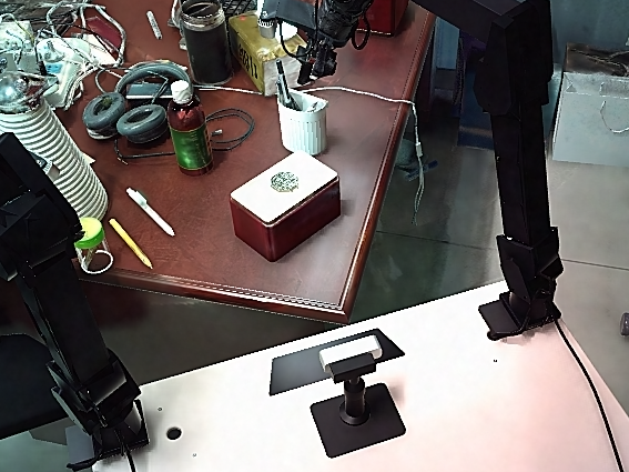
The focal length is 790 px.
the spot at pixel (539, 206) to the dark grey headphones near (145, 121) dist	0.72 m
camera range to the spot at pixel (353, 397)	0.99 m
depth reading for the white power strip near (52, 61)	1.57 m
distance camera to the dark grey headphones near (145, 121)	1.40 m
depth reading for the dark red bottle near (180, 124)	1.29 m
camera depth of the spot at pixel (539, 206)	1.02 m
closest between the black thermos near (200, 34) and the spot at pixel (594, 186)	The black thermos near (200, 34)
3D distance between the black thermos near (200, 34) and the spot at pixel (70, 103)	0.28 m
